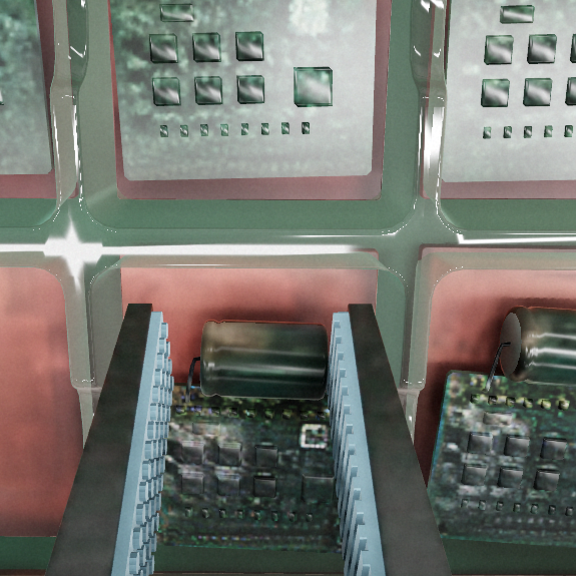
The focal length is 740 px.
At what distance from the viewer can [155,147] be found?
0.500 ft

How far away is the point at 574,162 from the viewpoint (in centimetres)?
15.7

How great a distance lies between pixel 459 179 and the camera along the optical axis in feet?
0.514

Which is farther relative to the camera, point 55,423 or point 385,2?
point 55,423

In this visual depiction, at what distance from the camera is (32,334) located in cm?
16.8

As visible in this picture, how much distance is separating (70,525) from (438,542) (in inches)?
2.13

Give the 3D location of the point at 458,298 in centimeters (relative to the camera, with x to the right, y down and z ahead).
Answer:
(3.9, 0.2, 17.0)

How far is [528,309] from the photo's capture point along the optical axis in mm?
161

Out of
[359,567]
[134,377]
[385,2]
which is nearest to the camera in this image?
[359,567]

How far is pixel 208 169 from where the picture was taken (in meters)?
0.154

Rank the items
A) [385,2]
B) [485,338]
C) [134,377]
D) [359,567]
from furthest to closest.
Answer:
[485,338]
[385,2]
[134,377]
[359,567]

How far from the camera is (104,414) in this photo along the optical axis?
0.124m

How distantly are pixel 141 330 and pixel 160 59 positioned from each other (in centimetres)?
5.4

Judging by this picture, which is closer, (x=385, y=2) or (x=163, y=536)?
(x=385, y=2)

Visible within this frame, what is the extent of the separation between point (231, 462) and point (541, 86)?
4.10 inches

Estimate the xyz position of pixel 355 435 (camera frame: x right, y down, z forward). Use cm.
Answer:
(1.1, 2.5, 12.3)

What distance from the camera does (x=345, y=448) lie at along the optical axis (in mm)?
129

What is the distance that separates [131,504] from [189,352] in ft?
0.203

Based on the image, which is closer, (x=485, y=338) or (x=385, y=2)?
(x=385, y=2)

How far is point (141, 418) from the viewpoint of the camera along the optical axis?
4.90 inches

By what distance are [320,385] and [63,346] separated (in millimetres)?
61

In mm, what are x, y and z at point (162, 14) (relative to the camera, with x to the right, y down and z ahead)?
(-24, -53, 144)

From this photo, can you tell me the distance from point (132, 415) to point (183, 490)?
5.4cm
